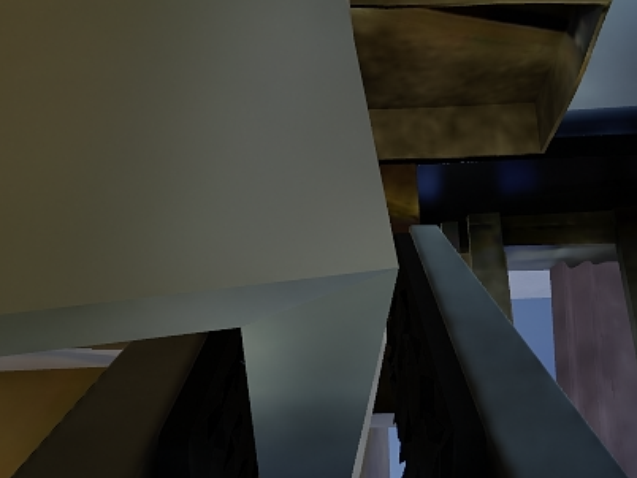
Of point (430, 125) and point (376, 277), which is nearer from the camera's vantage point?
point (376, 277)

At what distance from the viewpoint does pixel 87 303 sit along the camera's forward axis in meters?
0.021

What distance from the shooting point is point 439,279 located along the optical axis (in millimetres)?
67

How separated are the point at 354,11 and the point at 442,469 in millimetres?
631

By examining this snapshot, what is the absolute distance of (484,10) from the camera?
622mm

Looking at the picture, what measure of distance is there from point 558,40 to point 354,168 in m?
0.737

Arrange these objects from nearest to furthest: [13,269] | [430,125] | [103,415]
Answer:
1. [13,269]
2. [103,415]
3. [430,125]

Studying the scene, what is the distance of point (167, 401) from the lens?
0.044m

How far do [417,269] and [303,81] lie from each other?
0.049m

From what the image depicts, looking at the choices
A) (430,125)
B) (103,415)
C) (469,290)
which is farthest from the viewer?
(430,125)

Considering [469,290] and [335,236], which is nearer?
[335,236]

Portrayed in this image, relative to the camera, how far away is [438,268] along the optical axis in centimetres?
7.1

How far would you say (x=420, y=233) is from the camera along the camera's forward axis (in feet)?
0.280

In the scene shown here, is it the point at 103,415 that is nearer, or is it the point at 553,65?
the point at 103,415

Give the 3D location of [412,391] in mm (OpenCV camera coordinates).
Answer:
(9, 15, 63)

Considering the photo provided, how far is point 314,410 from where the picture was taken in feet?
0.099

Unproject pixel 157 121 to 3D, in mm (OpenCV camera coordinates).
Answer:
(-6, -4, 25)

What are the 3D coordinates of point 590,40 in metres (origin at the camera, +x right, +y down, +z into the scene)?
(0.243, -0.178, 0.573)

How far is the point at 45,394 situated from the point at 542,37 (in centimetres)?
60.3

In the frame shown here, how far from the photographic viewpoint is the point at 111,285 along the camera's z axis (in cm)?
2.1

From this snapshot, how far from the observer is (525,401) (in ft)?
0.141
